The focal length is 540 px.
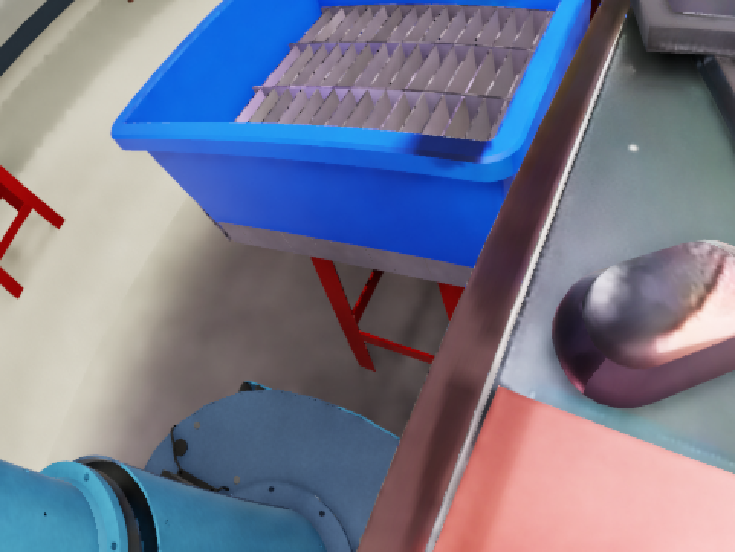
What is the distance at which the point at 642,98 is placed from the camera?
323 millimetres

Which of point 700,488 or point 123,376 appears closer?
point 700,488

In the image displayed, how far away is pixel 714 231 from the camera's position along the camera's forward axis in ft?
0.848

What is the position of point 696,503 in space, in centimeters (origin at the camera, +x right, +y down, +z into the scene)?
(10.9, 7.8, 14.8)

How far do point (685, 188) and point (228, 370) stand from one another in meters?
1.080

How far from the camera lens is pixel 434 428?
251 millimetres

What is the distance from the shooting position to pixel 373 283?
1.031 meters

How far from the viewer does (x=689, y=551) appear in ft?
0.460

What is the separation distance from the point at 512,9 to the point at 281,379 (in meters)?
0.847

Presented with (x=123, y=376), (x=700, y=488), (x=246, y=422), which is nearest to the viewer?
(x=700, y=488)

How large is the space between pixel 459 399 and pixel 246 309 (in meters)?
1.064

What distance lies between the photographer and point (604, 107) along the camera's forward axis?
1.065ft

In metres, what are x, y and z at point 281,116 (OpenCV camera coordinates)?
(-0.107, -0.184, 0.619)

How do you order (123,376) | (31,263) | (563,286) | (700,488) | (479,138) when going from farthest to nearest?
1. (31,263)
2. (123,376)
3. (479,138)
4. (563,286)
5. (700,488)

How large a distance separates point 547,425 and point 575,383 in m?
0.064

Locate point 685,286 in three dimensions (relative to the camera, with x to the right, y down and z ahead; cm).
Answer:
(13.9, 0.2, 20.8)

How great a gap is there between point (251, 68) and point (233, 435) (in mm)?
524

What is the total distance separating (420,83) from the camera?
1.969 ft

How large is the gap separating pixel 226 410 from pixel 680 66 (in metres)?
0.764

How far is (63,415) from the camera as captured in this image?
1.279 metres

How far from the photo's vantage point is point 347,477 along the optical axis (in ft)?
2.377

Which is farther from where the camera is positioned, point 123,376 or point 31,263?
point 31,263
